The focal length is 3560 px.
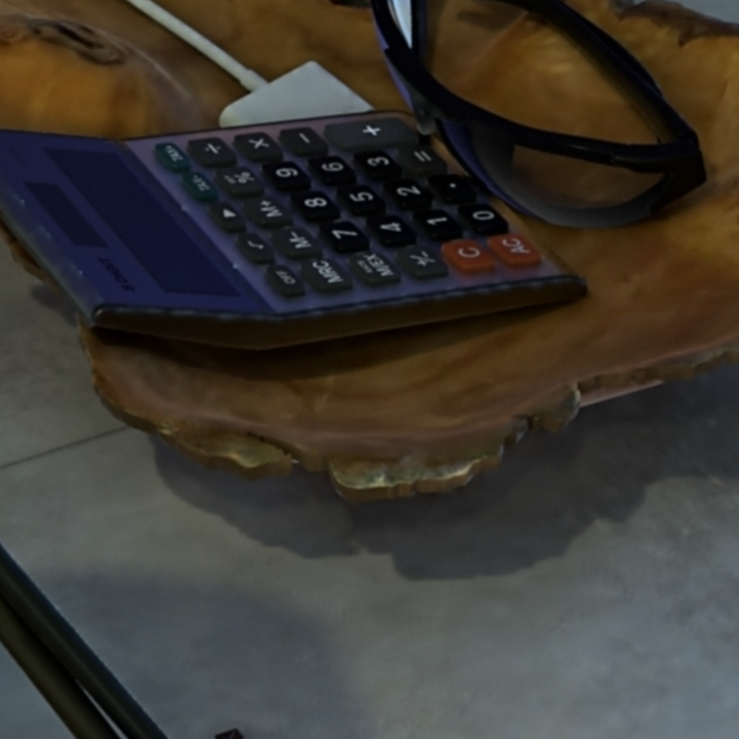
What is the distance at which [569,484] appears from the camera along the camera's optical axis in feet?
2.976

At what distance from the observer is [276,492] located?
0.904 m

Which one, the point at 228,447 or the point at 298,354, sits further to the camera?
the point at 298,354

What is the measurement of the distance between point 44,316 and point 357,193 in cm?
9.2

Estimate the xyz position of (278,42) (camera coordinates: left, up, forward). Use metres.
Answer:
(0.027, 0.096, 1.038)

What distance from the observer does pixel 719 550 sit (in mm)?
887

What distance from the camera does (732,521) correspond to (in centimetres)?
89.6

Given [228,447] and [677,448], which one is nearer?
[228,447]

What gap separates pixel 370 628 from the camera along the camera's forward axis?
86.3 cm

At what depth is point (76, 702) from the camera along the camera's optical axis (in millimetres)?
436

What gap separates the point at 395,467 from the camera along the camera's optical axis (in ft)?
2.745

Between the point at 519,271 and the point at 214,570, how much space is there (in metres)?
0.118

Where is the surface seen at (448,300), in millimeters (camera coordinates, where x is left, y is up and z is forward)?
(-20, 18, 914)

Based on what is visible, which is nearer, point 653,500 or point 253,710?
point 253,710

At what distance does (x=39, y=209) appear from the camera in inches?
35.75

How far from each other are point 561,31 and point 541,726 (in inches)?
9.37

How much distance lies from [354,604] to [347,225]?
0.115 metres
